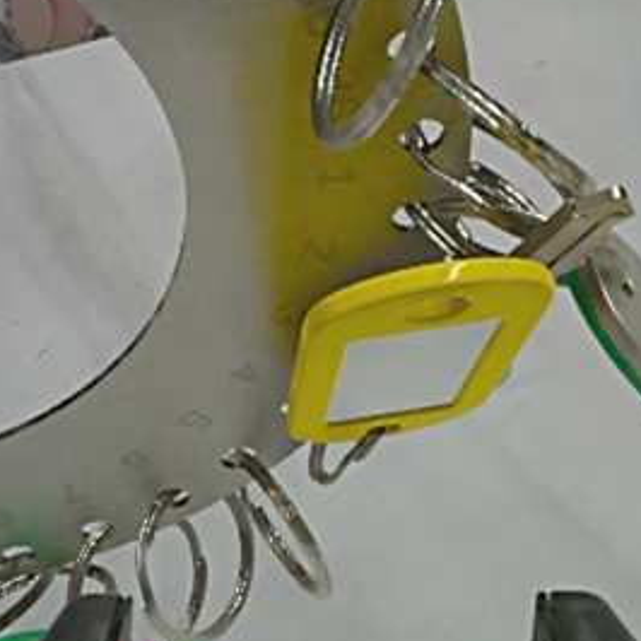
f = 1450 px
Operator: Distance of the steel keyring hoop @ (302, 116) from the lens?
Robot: Approx. 12.9 centimetres
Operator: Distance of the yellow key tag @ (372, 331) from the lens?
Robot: Approx. 12.2 centimetres
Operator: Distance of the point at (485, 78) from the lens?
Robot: Approx. 48.3 centimetres
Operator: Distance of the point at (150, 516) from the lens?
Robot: Approx. 16.9 centimetres
